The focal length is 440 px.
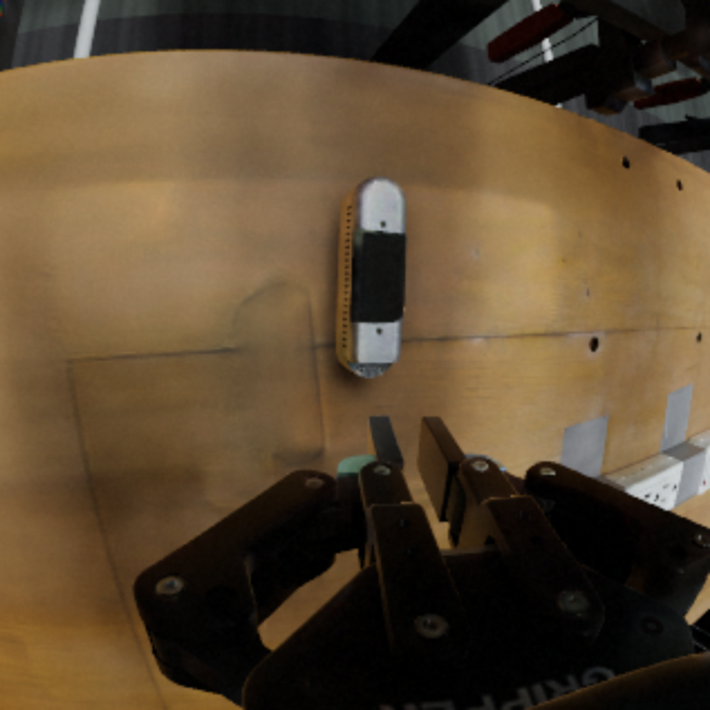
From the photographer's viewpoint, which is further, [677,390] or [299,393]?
[677,390]

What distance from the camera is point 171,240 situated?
17.4 cm

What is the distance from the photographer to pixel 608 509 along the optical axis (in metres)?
0.095

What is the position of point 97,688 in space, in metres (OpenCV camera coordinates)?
(-0.157, 0.213, 0.190)

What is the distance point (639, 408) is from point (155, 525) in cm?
33.4

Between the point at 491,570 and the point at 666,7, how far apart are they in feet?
1.032

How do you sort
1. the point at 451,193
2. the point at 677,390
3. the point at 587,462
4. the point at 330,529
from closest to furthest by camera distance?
the point at 330,529 < the point at 451,193 < the point at 587,462 < the point at 677,390

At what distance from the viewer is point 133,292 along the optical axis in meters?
0.172

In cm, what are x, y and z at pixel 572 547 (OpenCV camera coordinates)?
(6.4, 5.5, 11.0)

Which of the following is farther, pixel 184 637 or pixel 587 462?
pixel 587 462

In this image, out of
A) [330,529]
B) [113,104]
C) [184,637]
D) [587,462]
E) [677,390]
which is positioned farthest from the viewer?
[677,390]

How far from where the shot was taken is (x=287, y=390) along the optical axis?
20.1 centimetres

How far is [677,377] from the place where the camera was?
307 mm

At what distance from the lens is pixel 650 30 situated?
0.167 m

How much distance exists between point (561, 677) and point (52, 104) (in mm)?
252

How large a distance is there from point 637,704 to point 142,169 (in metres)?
0.213

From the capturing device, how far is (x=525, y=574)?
7.0 cm

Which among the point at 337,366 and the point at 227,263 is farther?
the point at 337,366

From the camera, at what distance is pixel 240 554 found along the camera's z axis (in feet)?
0.258

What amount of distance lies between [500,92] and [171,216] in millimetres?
191

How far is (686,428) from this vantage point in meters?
0.326

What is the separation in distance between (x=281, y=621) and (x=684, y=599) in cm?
21.4

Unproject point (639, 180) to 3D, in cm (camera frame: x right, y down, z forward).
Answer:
(20.9, -12.5, 26.1)
